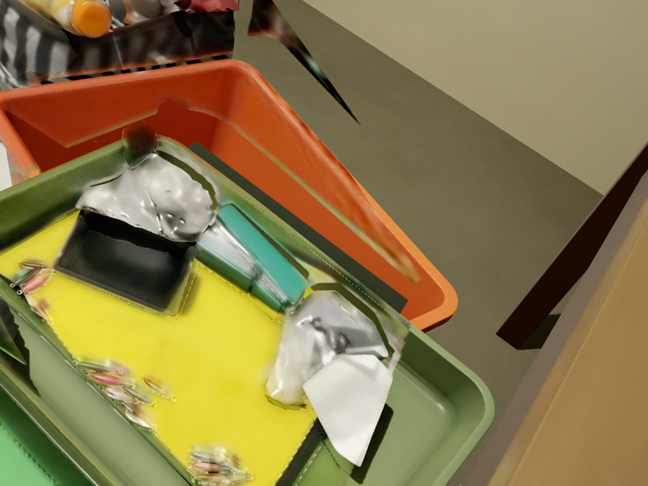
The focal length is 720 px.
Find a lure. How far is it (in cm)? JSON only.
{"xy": [39, 307], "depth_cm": 53.3}
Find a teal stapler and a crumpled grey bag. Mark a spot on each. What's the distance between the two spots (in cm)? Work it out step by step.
Teal stapler: pixel (236, 238), depth: about 60.0 cm
Crumpled grey bag: pixel (145, 197), depth: about 59.3 cm
Difference in the image plane: about 8.1 cm
Depth difference = 60.0 - 59.3 = 0.7 cm
Distance = sqrt(difference in the image plane^2 + depth difference^2) = sqrt(8.1^2 + 0.7^2) = 8.1 cm
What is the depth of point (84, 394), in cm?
51.3
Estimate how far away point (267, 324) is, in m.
0.588
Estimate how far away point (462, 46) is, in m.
1.357
